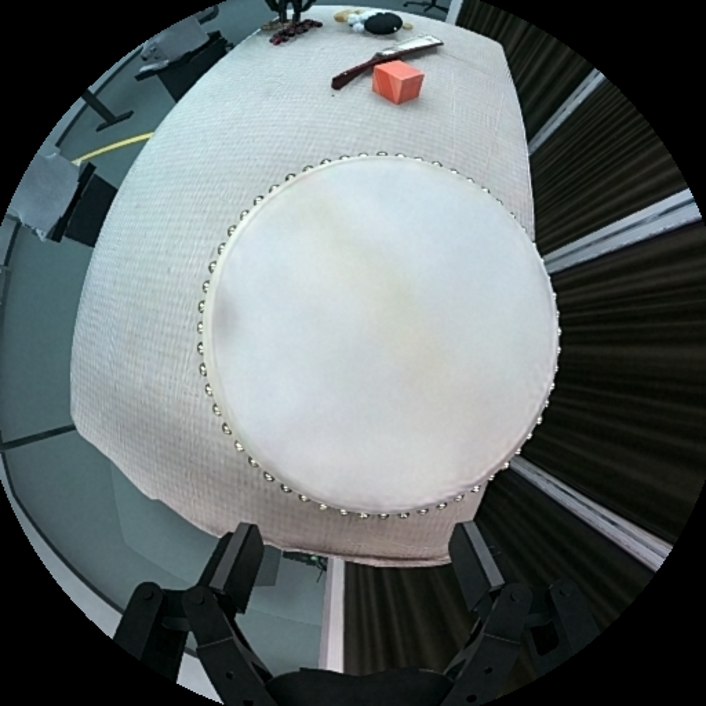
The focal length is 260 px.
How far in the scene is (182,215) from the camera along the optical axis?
236 millimetres

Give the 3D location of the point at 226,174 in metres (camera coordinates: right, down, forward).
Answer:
(-0.154, -0.218, 0.236)

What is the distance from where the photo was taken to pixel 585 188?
342 millimetres

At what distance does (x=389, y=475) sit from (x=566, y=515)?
0.427m

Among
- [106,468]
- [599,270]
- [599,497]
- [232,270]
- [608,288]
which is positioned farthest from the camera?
[106,468]

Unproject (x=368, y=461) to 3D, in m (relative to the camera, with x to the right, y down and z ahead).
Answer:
(0.007, 0.049, 0.111)

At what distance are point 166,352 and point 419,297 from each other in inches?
10.69

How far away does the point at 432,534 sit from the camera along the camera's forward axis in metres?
0.244

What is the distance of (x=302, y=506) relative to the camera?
24.1cm

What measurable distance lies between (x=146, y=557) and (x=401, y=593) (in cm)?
177.5

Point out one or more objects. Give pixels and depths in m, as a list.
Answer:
- orange red block [400,88]: 0.206 m
- drum [374,272]: 0.110 m

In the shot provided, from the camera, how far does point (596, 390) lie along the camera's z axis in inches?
12.08

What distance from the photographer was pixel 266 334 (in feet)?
0.359

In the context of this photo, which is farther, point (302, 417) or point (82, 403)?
point (82, 403)

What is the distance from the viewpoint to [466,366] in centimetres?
11.1

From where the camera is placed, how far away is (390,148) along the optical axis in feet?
0.785

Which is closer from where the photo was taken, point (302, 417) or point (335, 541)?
point (302, 417)

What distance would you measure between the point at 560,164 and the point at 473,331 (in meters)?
0.823
